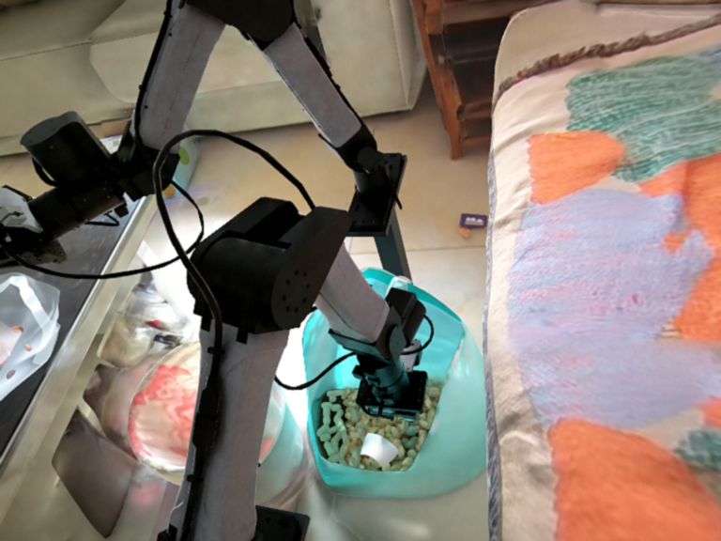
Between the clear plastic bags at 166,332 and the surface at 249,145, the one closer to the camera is the surface at 249,145.
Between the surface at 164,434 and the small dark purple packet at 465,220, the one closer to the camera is the surface at 164,434.
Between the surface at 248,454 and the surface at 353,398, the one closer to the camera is the surface at 248,454.
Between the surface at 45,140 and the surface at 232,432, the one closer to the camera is the surface at 232,432.
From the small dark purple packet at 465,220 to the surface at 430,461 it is 71.9cm.
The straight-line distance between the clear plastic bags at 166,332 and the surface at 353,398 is 43.5cm.
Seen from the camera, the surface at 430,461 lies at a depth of 71.8cm.
